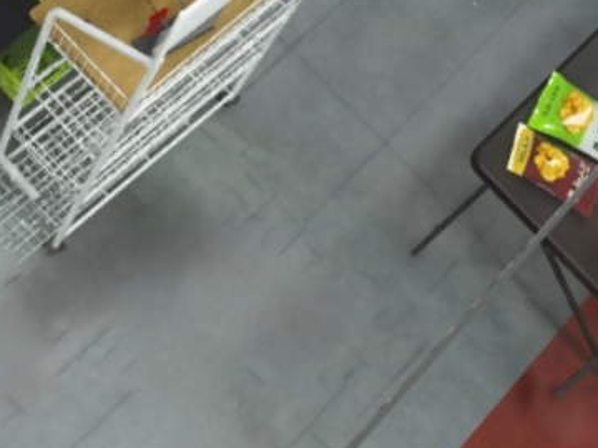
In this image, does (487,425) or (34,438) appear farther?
(487,425)

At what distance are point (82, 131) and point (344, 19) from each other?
3.016ft

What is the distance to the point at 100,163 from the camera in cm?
323.3

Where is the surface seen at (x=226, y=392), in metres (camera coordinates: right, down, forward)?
(-0.196, 0.456, 3.890)

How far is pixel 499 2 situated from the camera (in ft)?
15.072

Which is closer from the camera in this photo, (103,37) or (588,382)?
(103,37)

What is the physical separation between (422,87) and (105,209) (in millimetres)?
1086

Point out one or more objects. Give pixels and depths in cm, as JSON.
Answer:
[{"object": "green snack bag", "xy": [570, 105], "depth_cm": 360.5}, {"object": "maroon yellow snack bag", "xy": [550, 163], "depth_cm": 352.2}, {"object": "rack", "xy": [191, 14], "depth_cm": 262.9}]

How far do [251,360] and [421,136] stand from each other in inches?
35.58

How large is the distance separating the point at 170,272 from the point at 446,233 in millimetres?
855

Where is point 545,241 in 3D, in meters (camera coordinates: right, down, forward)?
(0.603, 0.043, 3.523)

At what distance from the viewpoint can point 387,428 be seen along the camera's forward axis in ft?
13.133

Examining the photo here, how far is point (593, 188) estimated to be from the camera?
3.572m

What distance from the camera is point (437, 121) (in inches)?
172.33

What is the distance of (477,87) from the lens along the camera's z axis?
446.3 cm

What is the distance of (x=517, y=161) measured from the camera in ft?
11.542

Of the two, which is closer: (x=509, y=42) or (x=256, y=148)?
(x=256, y=148)

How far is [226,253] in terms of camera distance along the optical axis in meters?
4.021
